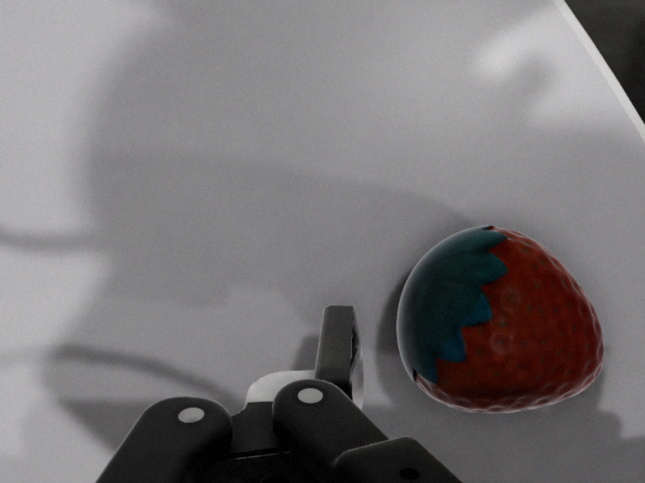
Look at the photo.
(1) Farther one, point x=32, y=366 or the red strawberry toy at pixel x=488, y=331?
Solution: Point x=32, y=366.
(2) how far point x=256, y=179 from the red strawberry toy at pixel x=488, y=331
Solution: About 7.0cm.
(3) hey which is further back, point x=6, y=454 or point x=256, y=179
Solution: Point x=6, y=454.
(4) distance from camera to point x=324, y=180?
Solution: About 18.6cm.
(5) Now find how far point x=407, y=271 is from point x=32, y=366.
Solution: About 10.9cm.
(6) What depth does the camera see point x=312, y=395 at?
Solution: About 11.8cm.
